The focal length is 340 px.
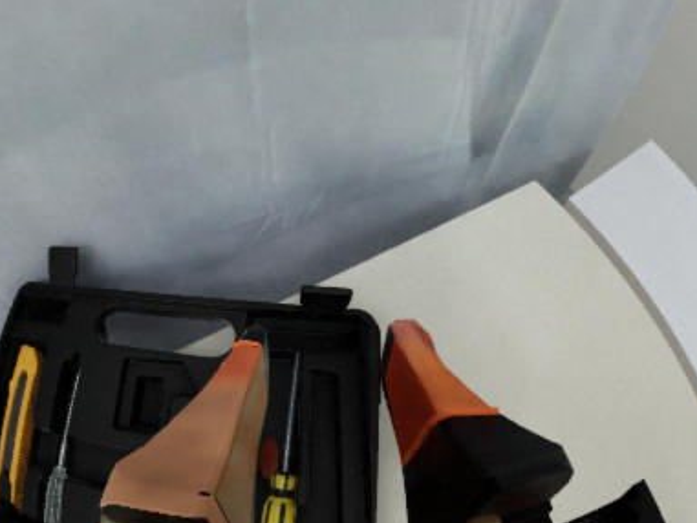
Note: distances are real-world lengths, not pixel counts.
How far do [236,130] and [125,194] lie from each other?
8.6 centimetres

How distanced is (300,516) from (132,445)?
9.9cm

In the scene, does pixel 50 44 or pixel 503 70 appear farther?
pixel 503 70

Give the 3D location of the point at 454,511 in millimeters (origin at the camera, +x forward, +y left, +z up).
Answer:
(53, -23, -48)

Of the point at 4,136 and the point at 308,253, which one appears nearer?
the point at 4,136

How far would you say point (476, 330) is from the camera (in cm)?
24.6

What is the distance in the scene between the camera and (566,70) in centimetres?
42.6

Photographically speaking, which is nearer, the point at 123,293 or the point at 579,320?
the point at 123,293

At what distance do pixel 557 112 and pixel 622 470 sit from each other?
1.859 feet

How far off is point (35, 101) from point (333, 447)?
0.247 m

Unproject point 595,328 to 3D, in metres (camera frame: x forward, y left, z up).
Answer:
(0.266, -0.237, -0.057)

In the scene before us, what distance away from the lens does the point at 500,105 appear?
35.5cm

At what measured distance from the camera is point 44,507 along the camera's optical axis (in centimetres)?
10.5

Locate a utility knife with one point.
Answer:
(17, 439)

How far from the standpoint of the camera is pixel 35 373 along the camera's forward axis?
14.5 cm

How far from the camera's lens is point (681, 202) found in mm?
477

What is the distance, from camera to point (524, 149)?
566 mm

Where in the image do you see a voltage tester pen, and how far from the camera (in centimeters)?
(55,501), 10.8 centimeters

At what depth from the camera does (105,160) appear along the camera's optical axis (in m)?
0.162
